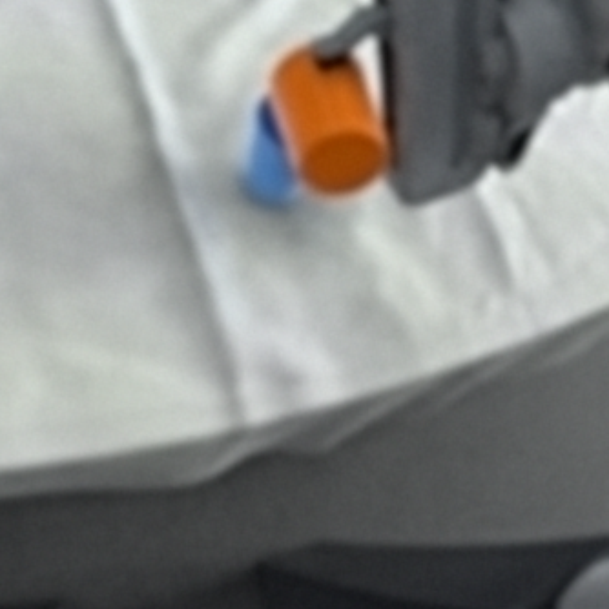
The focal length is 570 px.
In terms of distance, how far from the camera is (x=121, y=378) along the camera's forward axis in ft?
1.241

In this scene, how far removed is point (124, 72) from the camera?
1.556 ft

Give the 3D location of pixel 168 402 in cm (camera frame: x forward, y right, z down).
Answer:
(38.3, -9.1, 6.9)

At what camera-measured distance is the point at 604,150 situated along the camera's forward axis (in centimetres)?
63.9

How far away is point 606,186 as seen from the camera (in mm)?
611

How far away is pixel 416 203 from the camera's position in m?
0.407

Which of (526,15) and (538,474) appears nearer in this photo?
(526,15)

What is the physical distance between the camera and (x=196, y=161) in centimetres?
46.1

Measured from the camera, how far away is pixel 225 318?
41.3 centimetres

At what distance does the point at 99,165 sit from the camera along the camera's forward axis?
0.434m

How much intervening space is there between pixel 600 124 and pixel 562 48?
0.416m

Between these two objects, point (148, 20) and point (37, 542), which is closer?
point (148, 20)

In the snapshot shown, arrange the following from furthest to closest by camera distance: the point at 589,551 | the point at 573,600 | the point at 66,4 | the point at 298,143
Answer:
the point at 66,4 → the point at 589,551 → the point at 573,600 → the point at 298,143

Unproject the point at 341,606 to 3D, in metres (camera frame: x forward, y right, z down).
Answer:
(0.639, 0.062, 0.369)

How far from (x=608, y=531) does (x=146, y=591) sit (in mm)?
1113

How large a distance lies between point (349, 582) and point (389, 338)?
354 millimetres

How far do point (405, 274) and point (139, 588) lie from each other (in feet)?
2.688

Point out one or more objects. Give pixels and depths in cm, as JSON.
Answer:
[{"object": "orange cup", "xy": [340, 99], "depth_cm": 29.7}]
